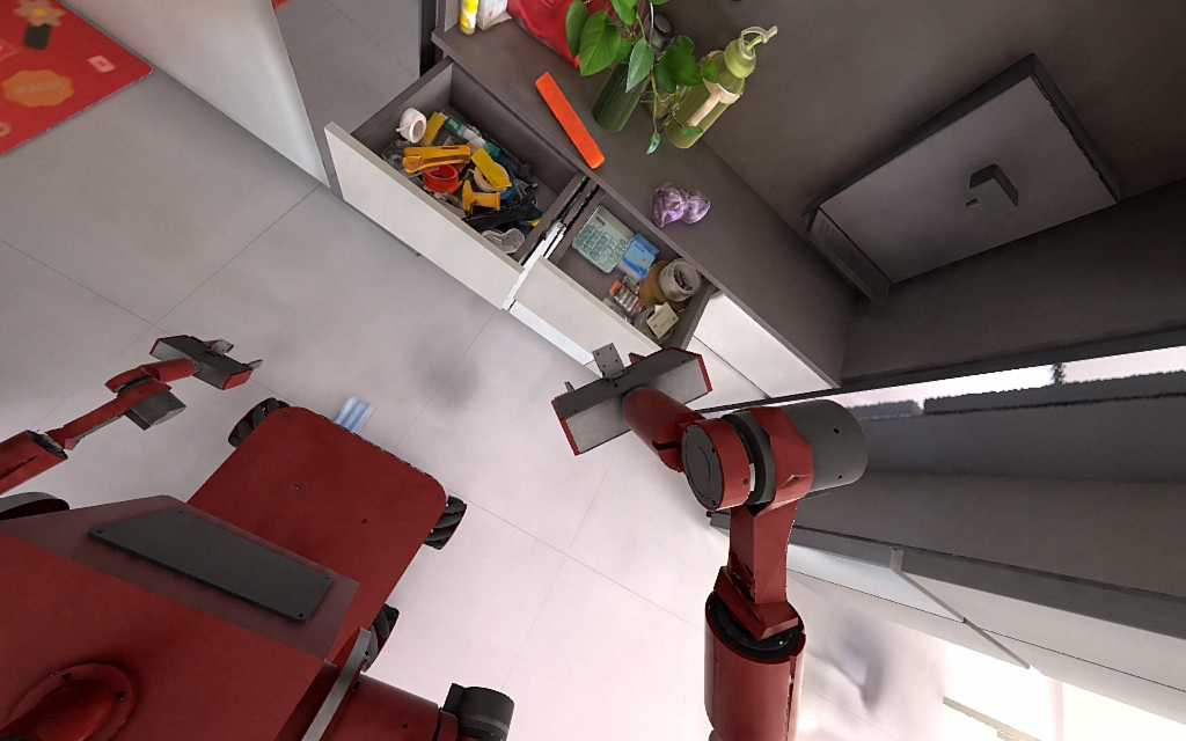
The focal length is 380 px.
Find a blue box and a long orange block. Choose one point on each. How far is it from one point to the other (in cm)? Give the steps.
Blue box: at (642, 258), depth ≈ 96.2 cm
Long orange block: at (555, 96), depth ≈ 79.3 cm
Offset across the image ≈ 35.1 cm
Depth offset = 96.2 - 79.3 = 16.9 cm
Distance = sqrt(offset across the image^2 + depth offset^2) = sqrt(35.1^2 + 16.9^2) = 39.0 cm
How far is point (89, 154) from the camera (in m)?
1.231
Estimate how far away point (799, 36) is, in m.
0.758
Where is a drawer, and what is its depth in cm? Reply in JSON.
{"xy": [470, 258], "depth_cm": 78.1}
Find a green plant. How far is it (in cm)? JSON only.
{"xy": [601, 49], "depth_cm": 70.7}
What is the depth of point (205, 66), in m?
1.218
